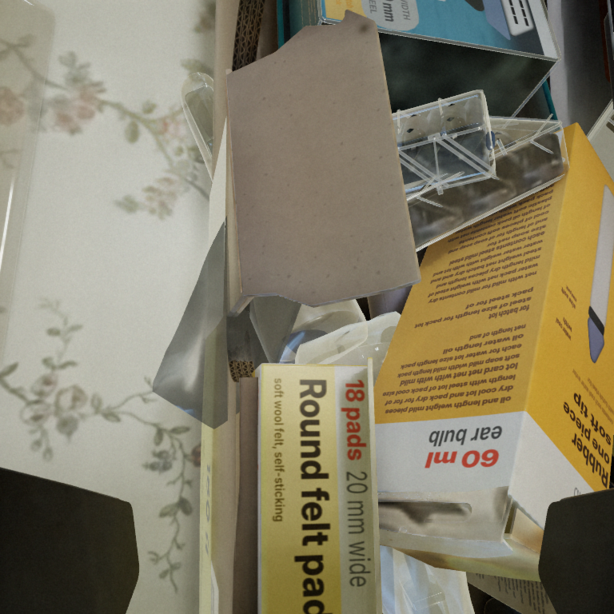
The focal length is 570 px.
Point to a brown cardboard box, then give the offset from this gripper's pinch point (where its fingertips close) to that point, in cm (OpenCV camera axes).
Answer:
(288, 165), offset (-0.8, -6.0, 4.7)

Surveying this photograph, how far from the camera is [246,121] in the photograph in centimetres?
12.9

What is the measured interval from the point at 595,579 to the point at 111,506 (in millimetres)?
54

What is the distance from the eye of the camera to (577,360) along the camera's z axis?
14.5cm

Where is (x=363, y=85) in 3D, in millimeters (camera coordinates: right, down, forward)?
(11, -45, 117)

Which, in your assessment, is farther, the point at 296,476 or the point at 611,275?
the point at 611,275

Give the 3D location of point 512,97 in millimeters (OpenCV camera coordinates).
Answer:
(70, -71, 194)

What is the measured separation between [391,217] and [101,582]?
3.00 inches

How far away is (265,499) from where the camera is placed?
0.111 metres

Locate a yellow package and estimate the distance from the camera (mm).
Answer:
(301,555), 110 mm

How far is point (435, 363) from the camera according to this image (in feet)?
0.501

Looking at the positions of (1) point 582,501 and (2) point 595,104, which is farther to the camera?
(2) point 595,104

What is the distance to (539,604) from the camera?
15.9cm

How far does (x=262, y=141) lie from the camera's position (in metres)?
0.126

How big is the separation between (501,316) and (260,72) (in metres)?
0.084

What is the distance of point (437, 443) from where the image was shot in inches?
5.25

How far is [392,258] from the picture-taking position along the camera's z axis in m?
0.107

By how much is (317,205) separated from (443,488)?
6.6 cm

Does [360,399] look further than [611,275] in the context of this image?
No
